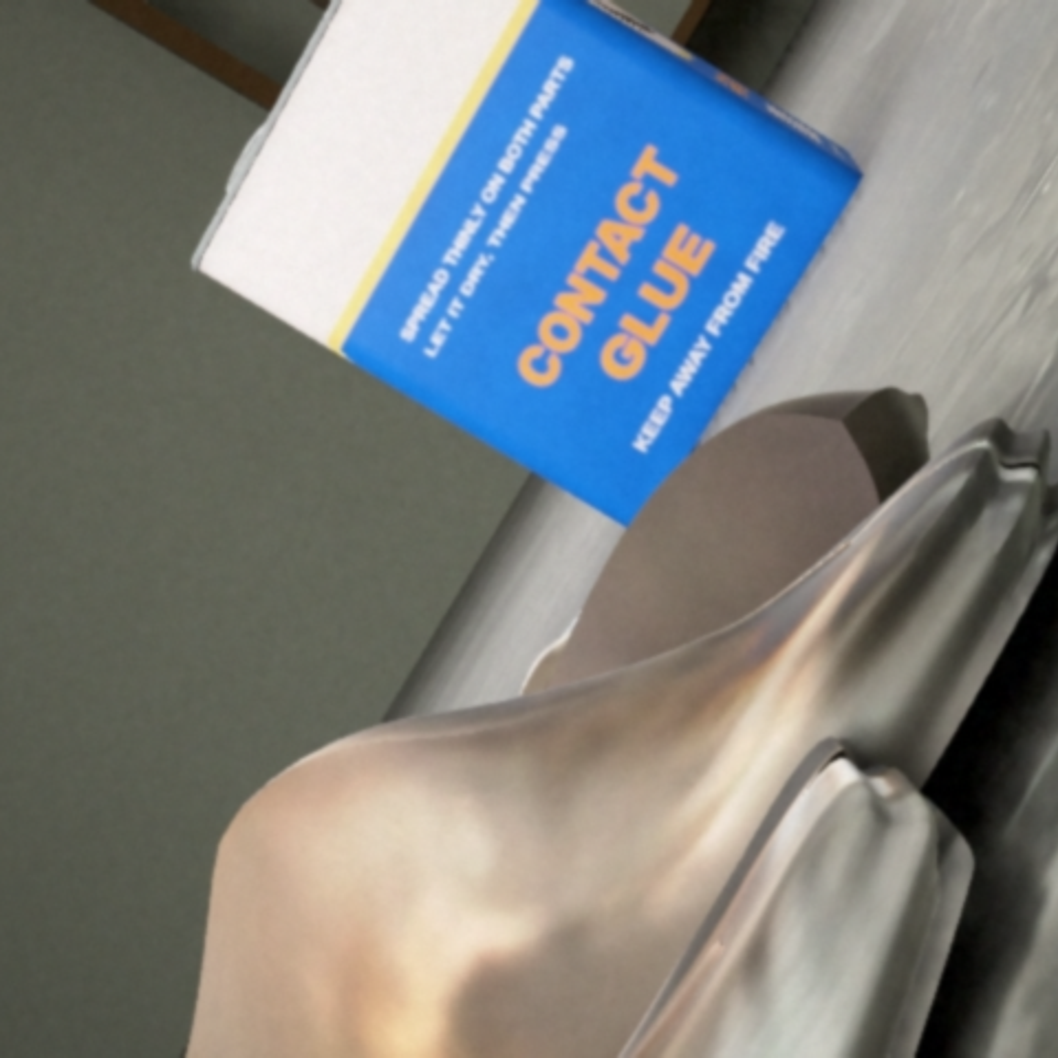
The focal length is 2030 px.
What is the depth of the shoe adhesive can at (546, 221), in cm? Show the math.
Actual span ≈ 26.7 cm
Opposite edges: (293, 70), (755, 346)
Span in pixels = √((755 - 293)² + (346 - 70)²) = 538 px
Depth = focal length · actual span / span in pixels = 2030 · 26.7 / 538 = 100.7 cm
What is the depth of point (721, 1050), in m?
0.257
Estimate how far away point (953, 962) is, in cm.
28.2
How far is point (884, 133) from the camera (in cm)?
104.0
